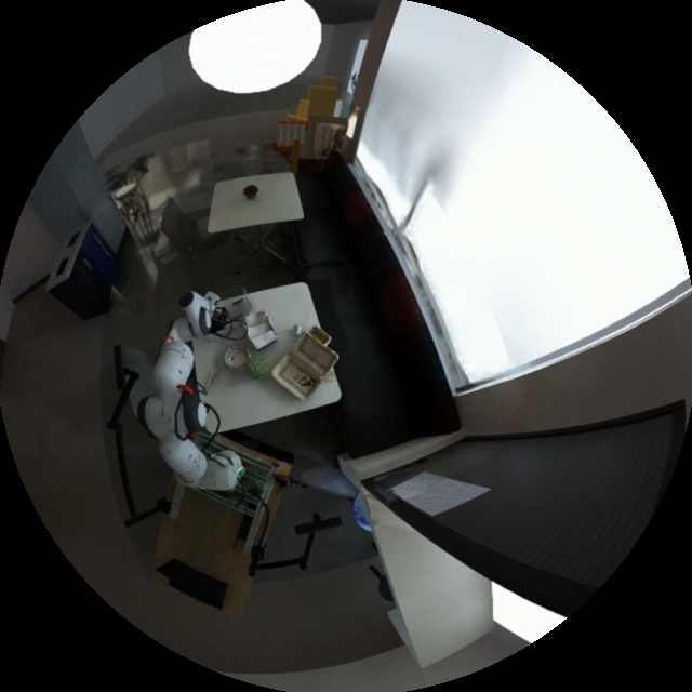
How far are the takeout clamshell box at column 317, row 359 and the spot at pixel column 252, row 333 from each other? distance from the takeout clamshell box at column 317, row 359 to the spot at pixel column 252, row 333 is roughly 37 centimetres
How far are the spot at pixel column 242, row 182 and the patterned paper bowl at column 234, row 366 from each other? distance from the spot at pixel column 242, row 182 to the patterned paper bowl at column 234, row 366 is roughly 173 centimetres
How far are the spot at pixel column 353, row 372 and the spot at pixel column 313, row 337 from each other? distance from the spot at pixel column 353, row 372 to the spot at pixel column 313, row 337 is roughly 49 centimetres
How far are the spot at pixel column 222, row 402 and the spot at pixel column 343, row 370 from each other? distance from the spot at pixel column 222, row 402 to the spot at pixel column 343, row 370 is roughly 79 centimetres
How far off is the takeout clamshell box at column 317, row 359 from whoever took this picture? In camera coordinates, the takeout clamshell box at column 317, row 359 has a depth of 126 centimetres.
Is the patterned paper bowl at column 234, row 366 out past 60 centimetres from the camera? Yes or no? yes
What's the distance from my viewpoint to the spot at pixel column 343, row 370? The camera's distance to the spot at pixel column 343, row 370 comes out to 159 centimetres.
